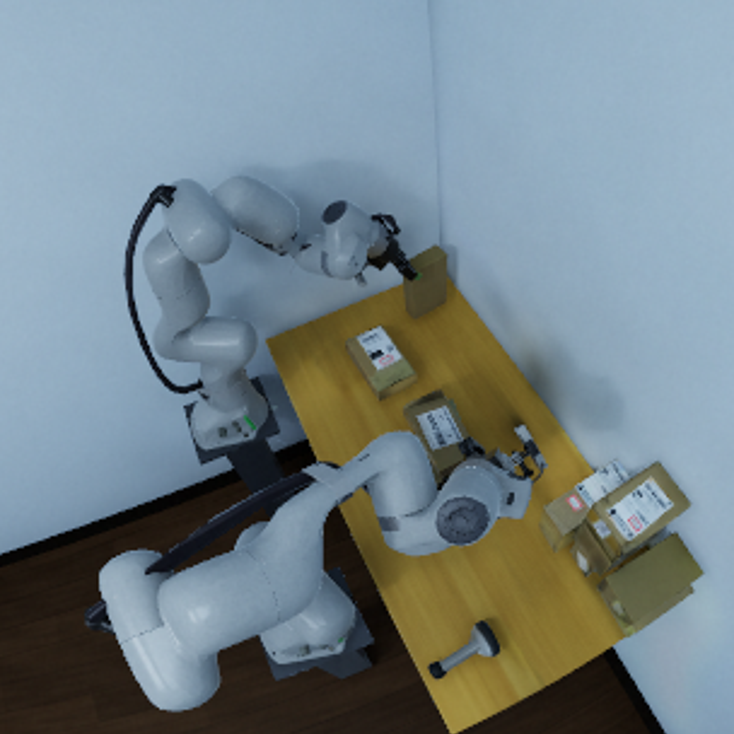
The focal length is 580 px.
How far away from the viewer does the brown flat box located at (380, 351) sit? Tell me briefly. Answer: I'd estimate 159 cm.
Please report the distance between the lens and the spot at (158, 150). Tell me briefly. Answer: 114 cm from the camera.
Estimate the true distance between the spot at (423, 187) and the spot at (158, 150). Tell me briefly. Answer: 73 cm
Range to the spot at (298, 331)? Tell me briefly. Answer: It's about 172 cm away.
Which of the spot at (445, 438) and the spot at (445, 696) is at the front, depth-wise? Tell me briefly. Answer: The spot at (445, 696) is closer to the camera.
